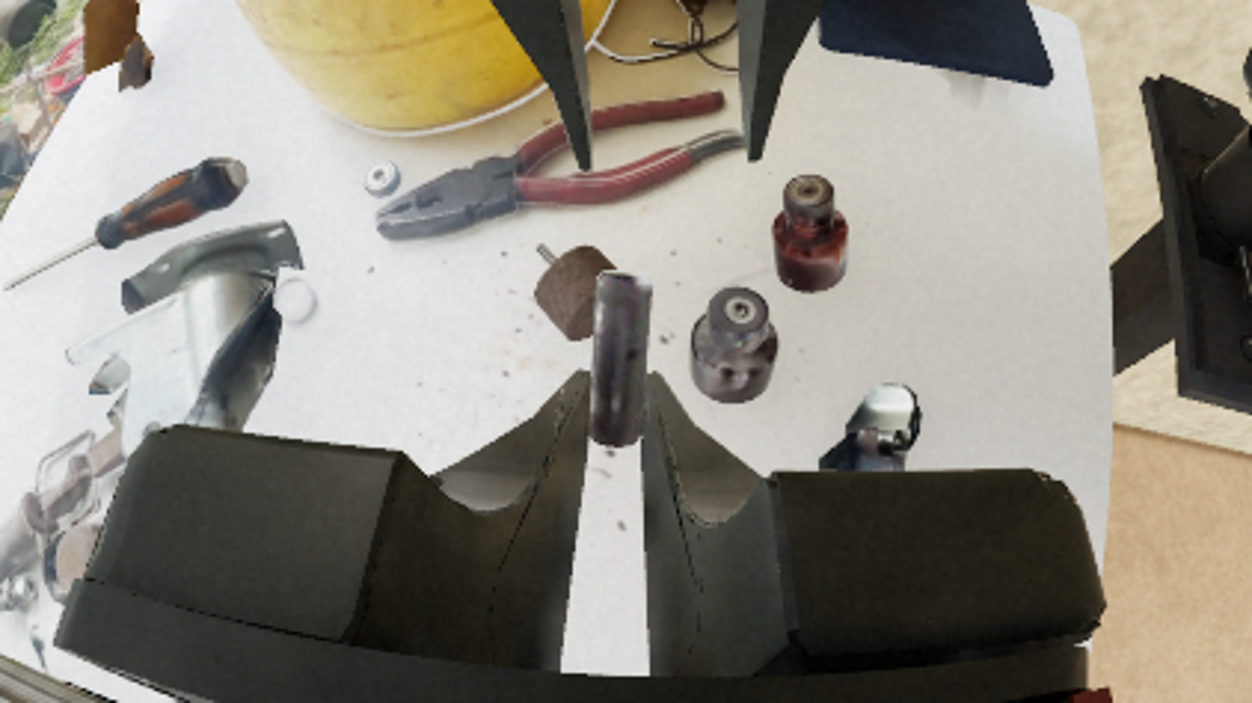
Operator: Which of the dark grey pin and the large metal bracket is at the greater distance from the camera? Return JSON.
Robot: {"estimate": "large metal bracket"}
Operator: How far is the red handled pliers at x=479, y=188 located from the red-brown stepped cylinder at x=796, y=235 in mm? Return JSON.
Robot: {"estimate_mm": 156}
Operator: The black tablet at x=903, y=19 to the dark grey pin at x=621, y=357, how far in mm? Return JSON.
Robot: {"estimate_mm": 347}
Operator: Width of the red-brown stepped cylinder at x=796, y=235 please. Give it in mm. Return JSON.
Robot: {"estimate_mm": 34}
Operator: How far back from the lens is the red handled pliers at x=479, y=188 in mm? Return JSON.
Robot: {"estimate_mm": 331}
